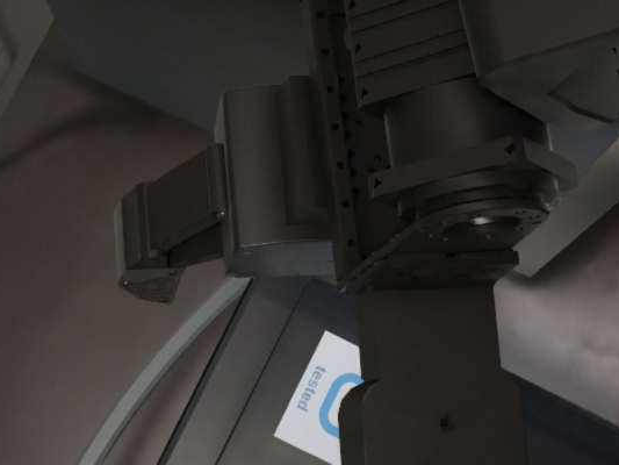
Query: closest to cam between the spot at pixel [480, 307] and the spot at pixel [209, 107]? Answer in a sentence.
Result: That would be the spot at pixel [480, 307].
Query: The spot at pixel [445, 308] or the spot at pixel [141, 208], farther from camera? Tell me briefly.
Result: Farther: the spot at pixel [141, 208]
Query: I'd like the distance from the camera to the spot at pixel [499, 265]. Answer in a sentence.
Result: The spot at pixel [499, 265] sits about 388 millimetres away.
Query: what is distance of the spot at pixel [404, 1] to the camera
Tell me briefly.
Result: Maybe 356 millimetres.
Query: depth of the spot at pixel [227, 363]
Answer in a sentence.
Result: That's 626 millimetres.
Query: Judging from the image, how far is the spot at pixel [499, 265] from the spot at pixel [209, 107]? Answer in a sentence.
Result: It comes to 499 millimetres.
